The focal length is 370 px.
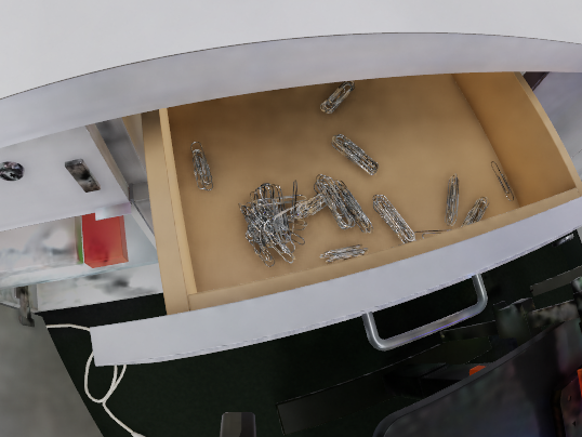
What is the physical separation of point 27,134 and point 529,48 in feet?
1.087

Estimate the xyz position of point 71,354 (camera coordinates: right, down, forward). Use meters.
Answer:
(-0.572, 0.374, 0.819)

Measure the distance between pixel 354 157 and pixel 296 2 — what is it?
0.541 ft

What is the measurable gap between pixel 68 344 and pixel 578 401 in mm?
1047

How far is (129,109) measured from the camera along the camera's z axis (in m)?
0.173

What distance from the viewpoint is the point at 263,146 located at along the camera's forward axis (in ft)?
1.055

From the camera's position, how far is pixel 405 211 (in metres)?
0.318

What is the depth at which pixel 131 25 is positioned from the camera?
0.506 feet

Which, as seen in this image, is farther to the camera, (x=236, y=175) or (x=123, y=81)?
(x=236, y=175)

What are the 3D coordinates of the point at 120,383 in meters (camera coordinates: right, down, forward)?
(-0.426, 0.434, 0.818)

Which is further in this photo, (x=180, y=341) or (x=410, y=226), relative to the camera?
(x=410, y=226)

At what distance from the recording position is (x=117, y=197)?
309 mm

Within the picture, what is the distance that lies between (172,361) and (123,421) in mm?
214

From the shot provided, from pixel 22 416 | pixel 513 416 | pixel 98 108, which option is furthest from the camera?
pixel 22 416

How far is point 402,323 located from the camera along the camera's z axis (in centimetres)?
98.1

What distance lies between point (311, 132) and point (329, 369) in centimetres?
75.2

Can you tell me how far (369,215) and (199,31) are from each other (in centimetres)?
20.8

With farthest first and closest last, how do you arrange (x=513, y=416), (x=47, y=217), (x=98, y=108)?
(x=47, y=217)
(x=513, y=416)
(x=98, y=108)

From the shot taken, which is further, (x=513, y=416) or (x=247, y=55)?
(x=513, y=416)

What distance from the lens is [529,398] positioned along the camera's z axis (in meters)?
0.228

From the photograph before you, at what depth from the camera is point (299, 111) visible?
0.341 m

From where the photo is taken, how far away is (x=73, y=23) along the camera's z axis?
15.2 cm

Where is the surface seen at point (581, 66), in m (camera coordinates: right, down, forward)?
(0.276, -0.133, 0.251)
